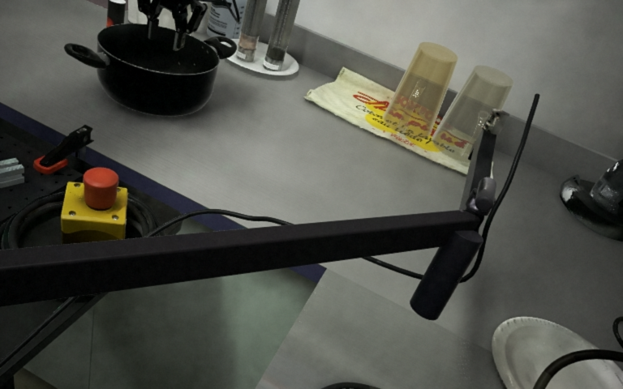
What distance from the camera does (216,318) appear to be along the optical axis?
0.98 metres

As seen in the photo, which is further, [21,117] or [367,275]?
[21,117]

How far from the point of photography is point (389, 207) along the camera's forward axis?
0.98 meters

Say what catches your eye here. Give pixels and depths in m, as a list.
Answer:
- printed dish towel [358,91]: 1.409 m
- black pot [130,61]: 1.121 m
- grinder [279,31]: 1.292 m

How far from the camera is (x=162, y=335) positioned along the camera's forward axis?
1076 mm

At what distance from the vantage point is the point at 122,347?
3.789 feet

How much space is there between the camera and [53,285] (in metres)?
0.28

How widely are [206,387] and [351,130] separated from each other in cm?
68.0

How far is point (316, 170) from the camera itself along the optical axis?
39.94 inches

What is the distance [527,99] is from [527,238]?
44.6cm

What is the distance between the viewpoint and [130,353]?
1155mm

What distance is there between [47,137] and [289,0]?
670 millimetres

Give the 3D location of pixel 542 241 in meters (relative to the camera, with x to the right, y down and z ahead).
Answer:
(0.483, 0.099, 1.044)

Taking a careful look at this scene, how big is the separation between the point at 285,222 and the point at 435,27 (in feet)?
3.17

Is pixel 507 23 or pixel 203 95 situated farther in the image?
pixel 507 23

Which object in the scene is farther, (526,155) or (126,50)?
(526,155)

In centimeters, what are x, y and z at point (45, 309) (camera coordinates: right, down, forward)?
(-29.2, 12.6, 54.7)

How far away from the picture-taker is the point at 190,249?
310 mm
